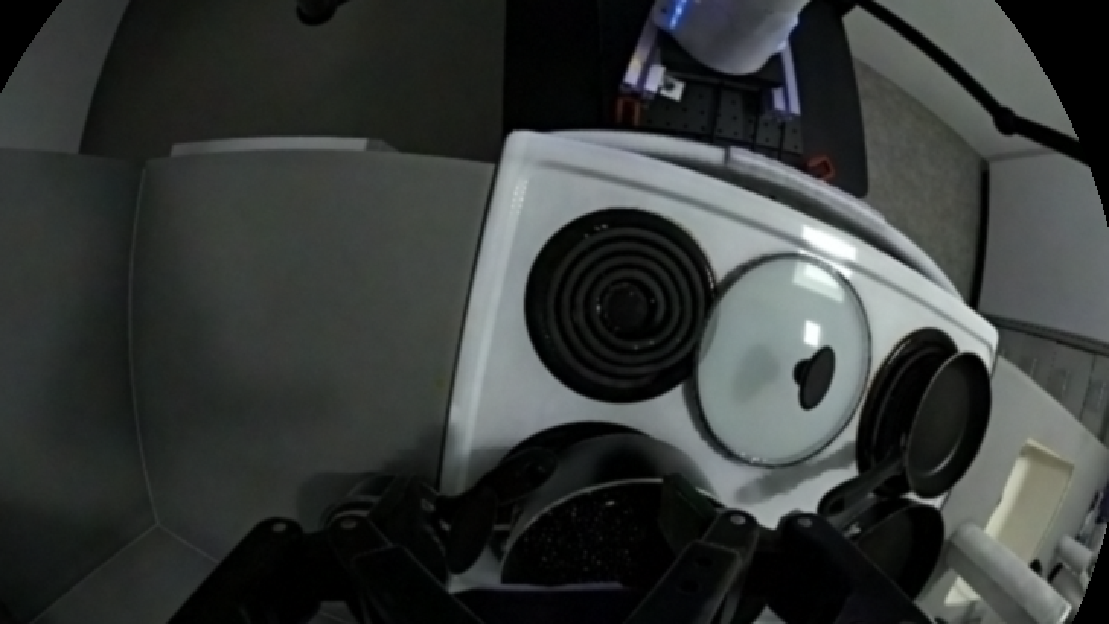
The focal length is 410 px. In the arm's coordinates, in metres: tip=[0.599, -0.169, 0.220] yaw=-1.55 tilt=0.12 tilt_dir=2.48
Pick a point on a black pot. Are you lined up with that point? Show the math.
Black pot: pixel (581, 471)
Spot straight below the gripper: (553, 357)
Offset right in the image ≈ 0.026 m
Offset up in the image ≈ -0.079 m
Image right, in the arm's axes = (cos(yaw), sin(yaw)) = (cos(-1.55), sin(-1.55)) = (0.021, -1.000)
Image up, in the arm's axes = (-sin(yaw), cos(yaw)) = (1.000, 0.021)
Move = offset right × image right + offset up × image up = 0.026 × (0.021, -1.000) + (-0.079) × (1.000, 0.021) = (-0.078, -0.028) m
New position = tip + move = (0.599, -0.169) + (-0.078, -0.028) = (0.521, -0.197) m
Length of the move = √((-0.078)² + (-0.028)²) = 0.083 m
Lined up (within 0.02 m)? 0.083 ≥ 0.02, so no
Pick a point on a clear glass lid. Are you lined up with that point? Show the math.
Clear glass lid: pixel (779, 370)
Spot straight below the gripper: (553, 357)
Offset right in the image ≈ 0.222 m
Offset up in the image ≈ -0.003 m
Image right, in the arm's axes = (cos(yaw), sin(yaw)) = (cos(-1.55), sin(-1.55)) = (0.021, -1.000)
Image up, in the arm's axes = (-sin(yaw), cos(yaw)) = (1.000, 0.021)
Move = offset right × image right + offset up × image up = 0.222 × (0.021, -1.000) + (-0.003) × (1.000, 0.021) = (0.002, -0.222) m
New position = tip + move = (0.599, -0.169) + (0.002, -0.222) = (0.601, -0.391) m
Length of the move = √(0.002² + (-0.222)²) = 0.222 m
Lined up (within 0.02 m)? 0.222 ≥ 0.02, so no
